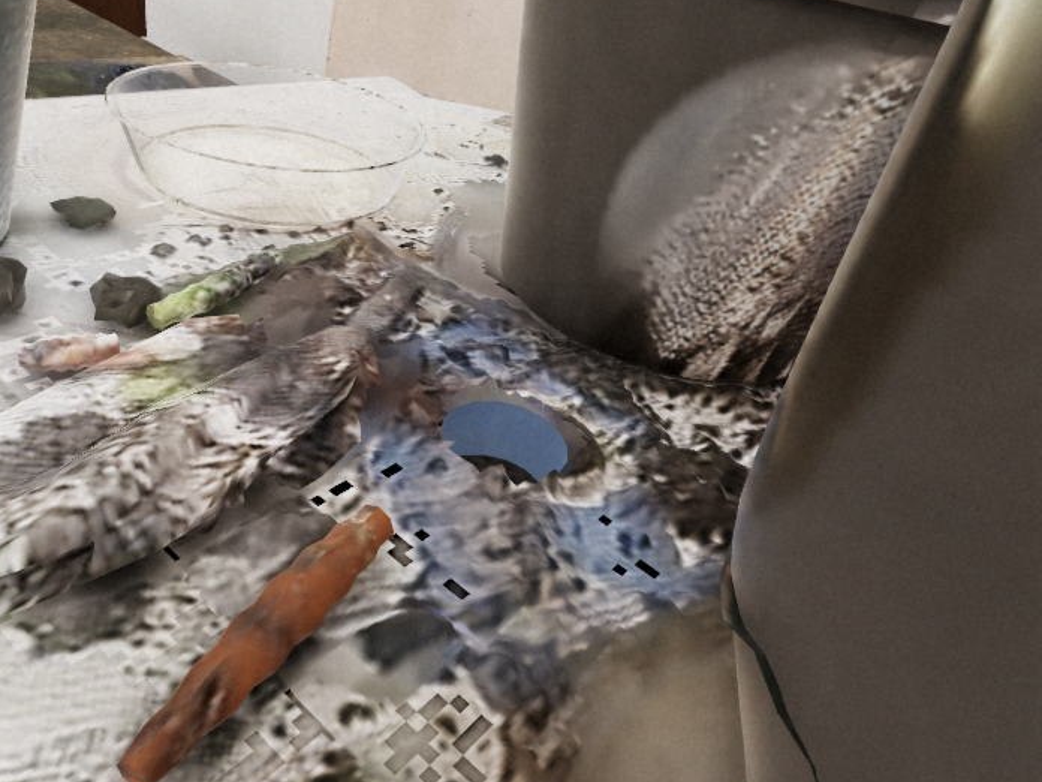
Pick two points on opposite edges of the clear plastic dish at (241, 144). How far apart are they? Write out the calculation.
Real span ~ 11.8 cm
Edge pixels: (121, 124), (408, 165)
Apparent span = sqrt((408 - 121)**2 + (165 - 124)**2) = 290 px
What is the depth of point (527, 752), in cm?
15.7
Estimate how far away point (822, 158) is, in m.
0.230
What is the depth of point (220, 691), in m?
0.143
